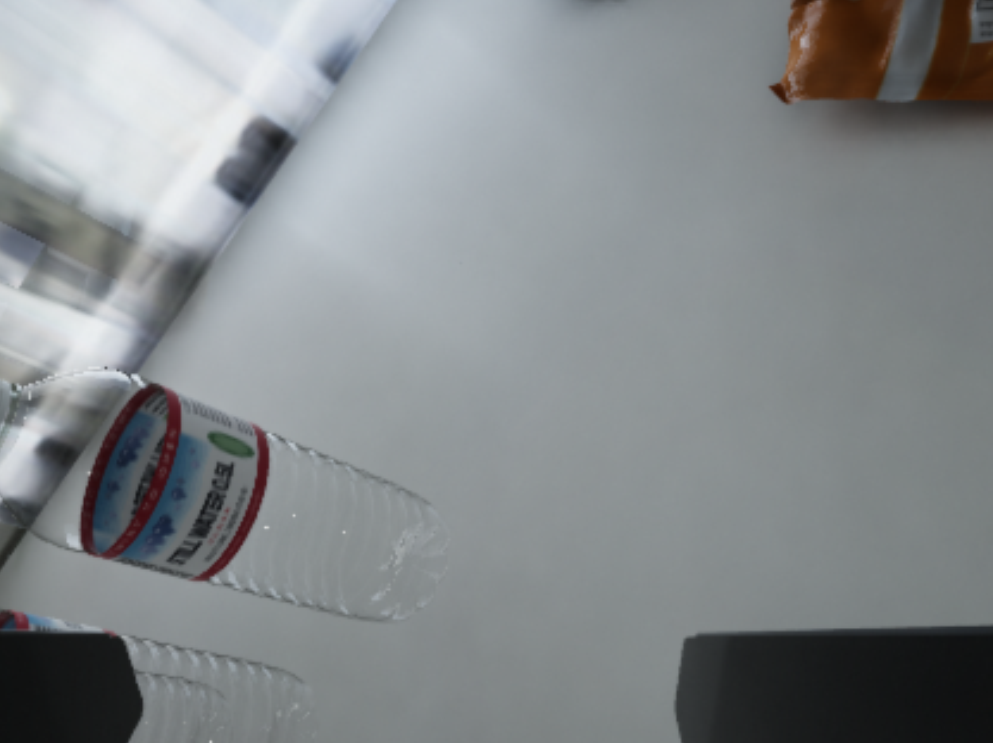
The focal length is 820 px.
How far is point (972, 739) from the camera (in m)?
0.04
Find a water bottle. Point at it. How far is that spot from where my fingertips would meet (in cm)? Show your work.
Where the fingertips would meet: pixel (405, 669), depth ≈ 9.4 cm
Water bottle: pixel (125, 477), depth ≈ 26.0 cm
Forward = object depth - fingertip depth = 26.0 - 9.4 = 16.6 cm
Right of the fingertips ≈ -11.0 cm
Down from the fingertips ≈ -1.8 cm
Straight-line distance = sqrt(forward^2 + right^2 + down^2) = sqrt(16.6^2 + (-11.0)^2 + (-1.8)^2) = 20.0 cm
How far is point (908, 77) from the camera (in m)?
0.27
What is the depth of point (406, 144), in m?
0.53
